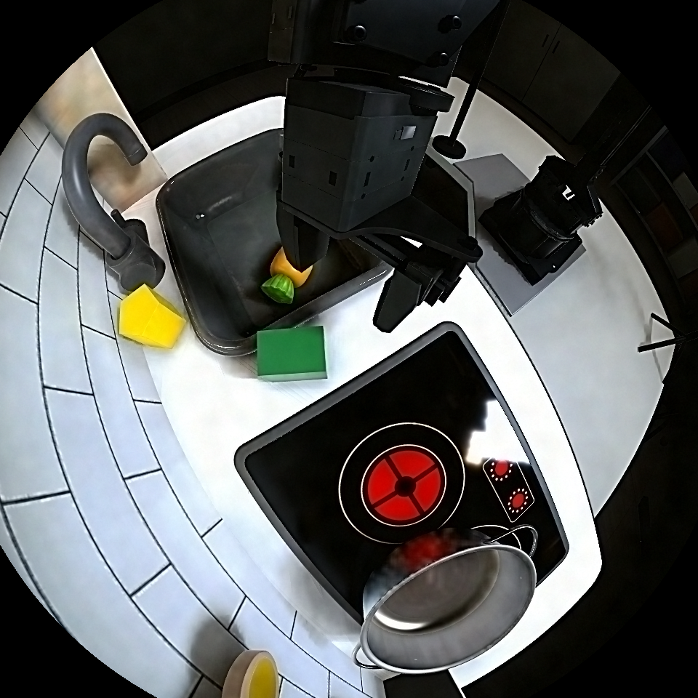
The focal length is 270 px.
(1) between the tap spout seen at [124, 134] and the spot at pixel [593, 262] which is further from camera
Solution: Of the pair the tap spout seen at [124, 134] and the spot at pixel [593, 262], the one farther out is the spot at pixel [593, 262].
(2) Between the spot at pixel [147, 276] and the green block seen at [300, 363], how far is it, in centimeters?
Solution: The distance separating the green block seen at [300, 363] and the spot at pixel [147, 276] is roughly 15.4 centimeters.
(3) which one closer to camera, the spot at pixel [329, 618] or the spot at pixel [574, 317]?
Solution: Of the two, the spot at pixel [329, 618] and the spot at pixel [574, 317], the one nearest the camera is the spot at pixel [329, 618].
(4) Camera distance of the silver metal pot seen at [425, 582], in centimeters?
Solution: The camera is separated from the silver metal pot seen at [425, 582] by 14.8 centimeters.
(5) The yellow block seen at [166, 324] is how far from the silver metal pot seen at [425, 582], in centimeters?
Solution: The segment joining the silver metal pot seen at [425, 582] and the yellow block seen at [166, 324] has a length of 27.5 centimeters.
